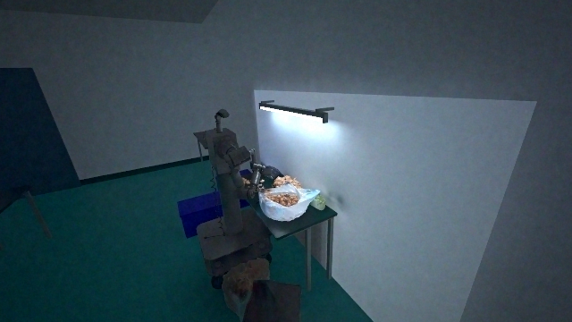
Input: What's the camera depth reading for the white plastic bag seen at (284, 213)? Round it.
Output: 5 ft.
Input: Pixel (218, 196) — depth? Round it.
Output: 9 ft.
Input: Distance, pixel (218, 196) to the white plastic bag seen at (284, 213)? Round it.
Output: 5 ft.
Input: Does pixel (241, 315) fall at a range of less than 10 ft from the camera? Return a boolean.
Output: True
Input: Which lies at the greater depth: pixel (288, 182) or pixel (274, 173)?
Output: Pixel (274, 173).
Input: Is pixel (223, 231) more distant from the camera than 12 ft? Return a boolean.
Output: False
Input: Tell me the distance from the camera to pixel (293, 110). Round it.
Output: 6 ft.
